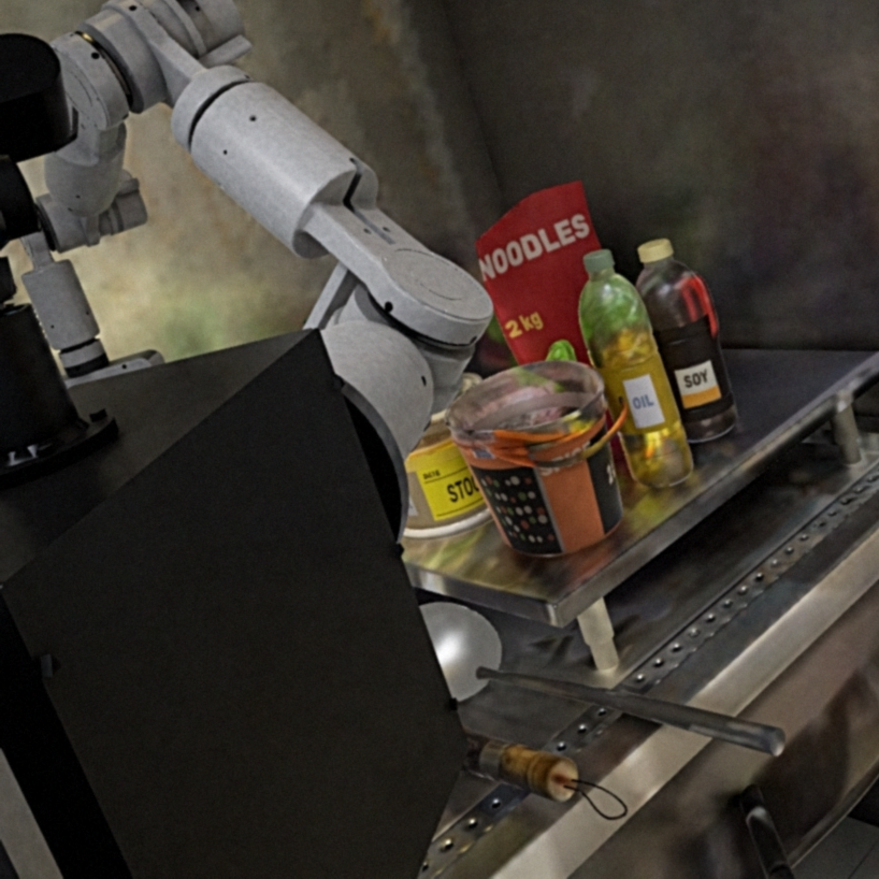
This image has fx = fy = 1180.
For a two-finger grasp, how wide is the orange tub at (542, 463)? The orange tub at (542, 463) has a width of 0.18 m.
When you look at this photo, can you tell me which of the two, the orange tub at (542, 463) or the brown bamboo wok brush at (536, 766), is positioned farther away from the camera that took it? Given the orange tub at (542, 463) and the brown bamboo wok brush at (536, 766), the farther one from the lens is the orange tub.
